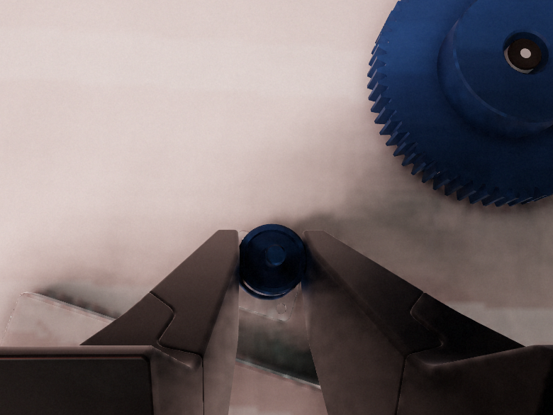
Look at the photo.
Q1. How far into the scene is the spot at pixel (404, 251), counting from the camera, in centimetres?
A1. It's 13.8 cm away.

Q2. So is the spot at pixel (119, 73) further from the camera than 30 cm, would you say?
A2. no

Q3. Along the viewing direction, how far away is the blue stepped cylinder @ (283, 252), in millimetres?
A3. Roughly 98 mm from the viewpoint.

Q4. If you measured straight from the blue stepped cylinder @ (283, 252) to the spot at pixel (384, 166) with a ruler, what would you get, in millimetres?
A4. It's about 54 mm.

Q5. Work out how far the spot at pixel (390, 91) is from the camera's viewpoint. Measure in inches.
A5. Roughly 5.4 in from the viewpoint.

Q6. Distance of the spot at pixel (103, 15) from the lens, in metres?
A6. Roughly 0.145 m.

